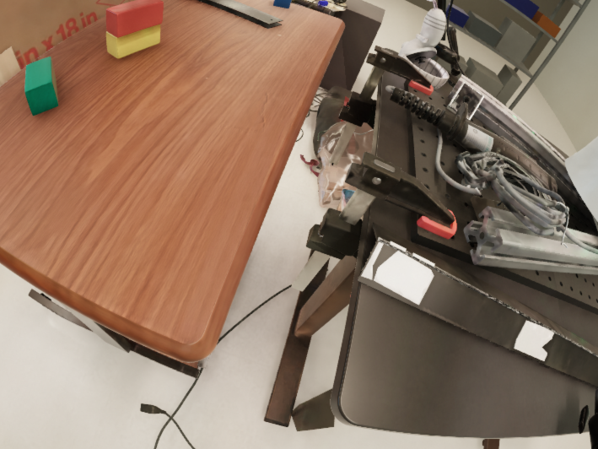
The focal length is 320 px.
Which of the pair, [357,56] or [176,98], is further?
[357,56]

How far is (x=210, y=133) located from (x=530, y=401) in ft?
1.204

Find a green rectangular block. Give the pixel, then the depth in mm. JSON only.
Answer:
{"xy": [46, 98], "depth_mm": 209}

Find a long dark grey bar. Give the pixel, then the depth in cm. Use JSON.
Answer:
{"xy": [399, 280], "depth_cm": 22.5}

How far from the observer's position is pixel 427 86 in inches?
16.37

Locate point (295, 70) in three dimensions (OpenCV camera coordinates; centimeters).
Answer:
(-0.4, -18.1, 34.3)

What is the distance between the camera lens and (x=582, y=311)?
27.8 centimetres

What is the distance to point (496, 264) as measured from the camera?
251mm

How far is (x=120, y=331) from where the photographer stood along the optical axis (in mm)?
156

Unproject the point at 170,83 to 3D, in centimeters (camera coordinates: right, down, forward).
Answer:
(-12.7, -14.0, 27.6)

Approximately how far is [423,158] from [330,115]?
111.5 centimetres

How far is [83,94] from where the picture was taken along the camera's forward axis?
240mm

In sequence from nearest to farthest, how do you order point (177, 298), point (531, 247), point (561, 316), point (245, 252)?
point (177, 298), point (245, 252), point (531, 247), point (561, 316)

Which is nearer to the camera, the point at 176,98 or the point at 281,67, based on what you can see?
the point at 176,98

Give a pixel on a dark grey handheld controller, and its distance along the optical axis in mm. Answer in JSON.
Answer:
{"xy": [491, 147], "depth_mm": 325}

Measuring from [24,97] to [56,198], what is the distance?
6.37 inches

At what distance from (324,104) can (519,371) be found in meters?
1.397

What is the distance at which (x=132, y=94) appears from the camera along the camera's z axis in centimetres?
25.4

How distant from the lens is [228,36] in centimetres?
35.8

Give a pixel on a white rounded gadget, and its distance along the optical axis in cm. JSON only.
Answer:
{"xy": [430, 29], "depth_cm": 41.6}

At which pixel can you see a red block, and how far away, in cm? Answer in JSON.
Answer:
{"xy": [131, 16], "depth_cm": 24.9}

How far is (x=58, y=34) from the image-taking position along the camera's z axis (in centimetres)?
29.0
